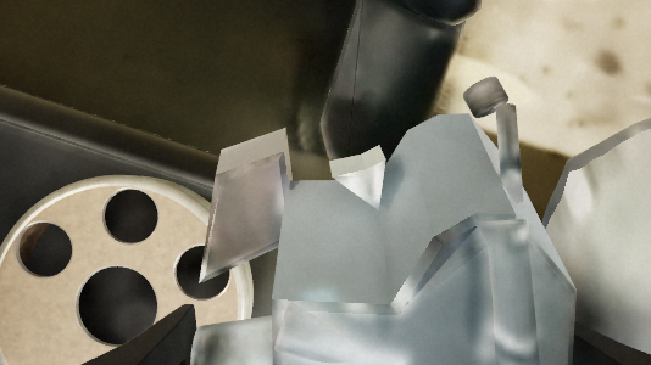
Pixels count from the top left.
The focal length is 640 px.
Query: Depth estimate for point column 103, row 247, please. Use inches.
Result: ~9.9 inches.
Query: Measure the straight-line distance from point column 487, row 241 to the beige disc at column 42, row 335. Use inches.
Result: ~7.7 inches.
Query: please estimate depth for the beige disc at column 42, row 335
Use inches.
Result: ~9.8 inches.
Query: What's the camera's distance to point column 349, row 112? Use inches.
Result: ~17.5 inches.
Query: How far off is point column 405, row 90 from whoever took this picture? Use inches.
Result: ~17.6 inches.
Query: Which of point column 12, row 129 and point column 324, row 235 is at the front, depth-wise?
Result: Point column 324, row 235.
